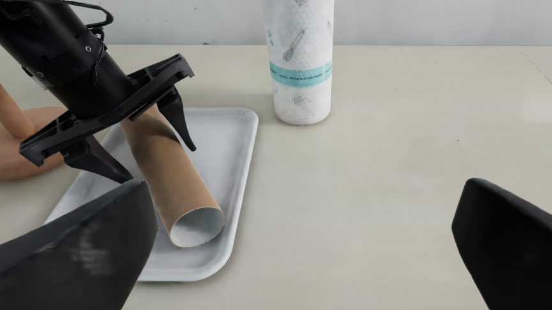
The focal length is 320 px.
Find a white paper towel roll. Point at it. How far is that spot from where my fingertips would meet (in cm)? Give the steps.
Where the fingertips would meet: pixel (304, 204), depth ≈ 10.8 cm
White paper towel roll: pixel (311, 23), depth ≈ 34.8 cm
Ahead = object depth - fingertip depth = 34.8 - 10.8 = 24.0 cm
Right of the fingertips ≈ 0.6 cm
Down from the fingertips ≈ -18.0 cm
Total distance = √(ahead² + right² + down²) = √(24.0² + 0.6² + (-18.0)²) = 30.0 cm
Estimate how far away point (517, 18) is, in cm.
56.7
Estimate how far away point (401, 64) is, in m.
0.560
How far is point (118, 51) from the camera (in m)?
0.620
